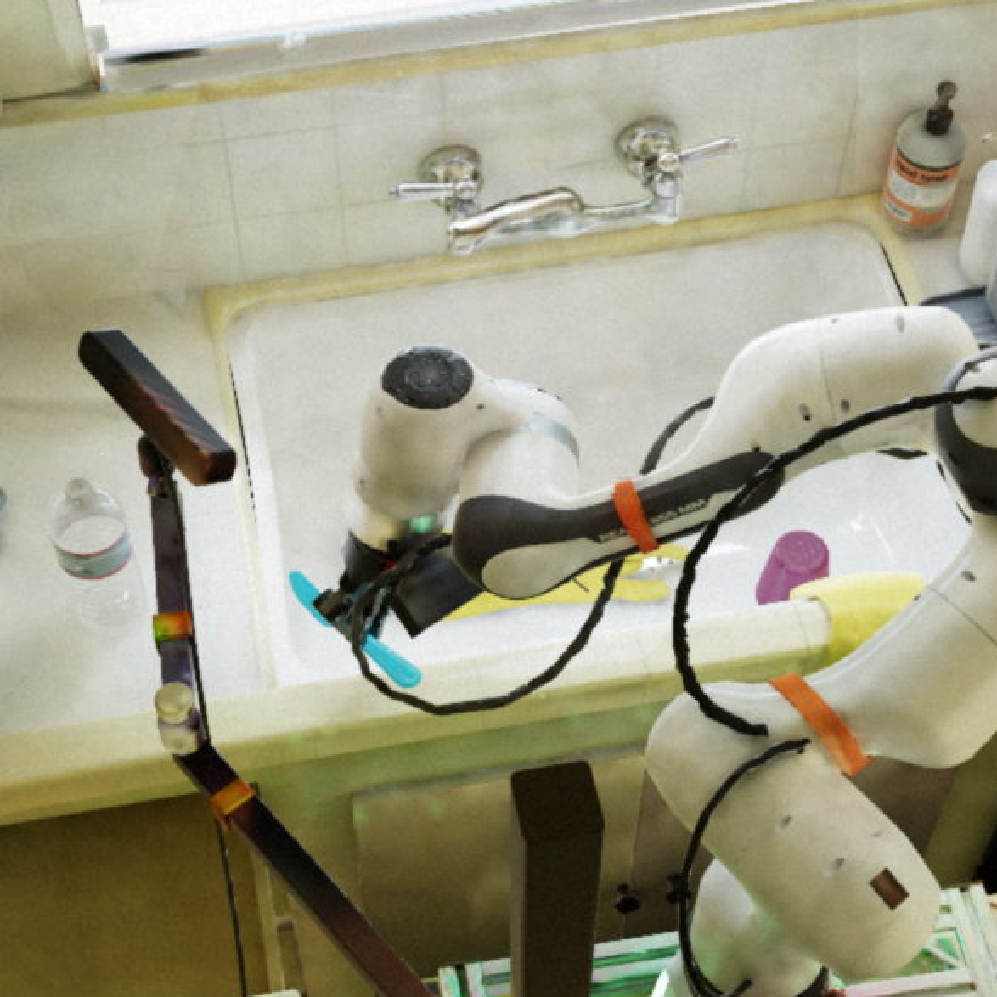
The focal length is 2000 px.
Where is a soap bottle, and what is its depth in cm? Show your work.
Position in the image: (923, 211)
Edges: (890, 164), (957, 181)
Apparent size = √((957 − 890)² + (181 − 164)²) = 69 px
Actual size ≈ 7.4 cm
Distance from the camera = focal length × actual size / apparent size = 2000 × 7.4 / 69 = 214.5 cm
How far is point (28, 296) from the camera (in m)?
2.08
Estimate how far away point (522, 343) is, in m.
2.21
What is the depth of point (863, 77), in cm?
205.7
